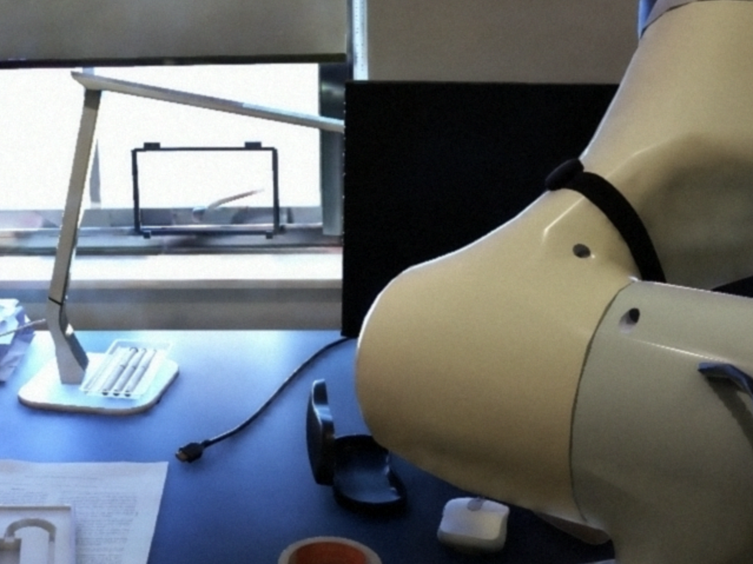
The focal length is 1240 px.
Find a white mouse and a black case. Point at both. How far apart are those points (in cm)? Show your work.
White mouse: at (488, 523), depth ~ 118.7 cm
Black case: at (343, 463), depth ~ 137.4 cm
Gap in the image plane ~ 12.0 cm
Depth gap = 137.4 - 118.7 = 18.7 cm
Total distance = sqrt(gap in the image plane**2 + depth gap**2) = sqrt(12.0**2 + 18.7**2) = 22.2 cm
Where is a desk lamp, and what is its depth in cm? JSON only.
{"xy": [65, 383], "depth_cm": 160.8}
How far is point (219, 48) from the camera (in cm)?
191.2
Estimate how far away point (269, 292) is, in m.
1.928
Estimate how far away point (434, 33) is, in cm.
180.9
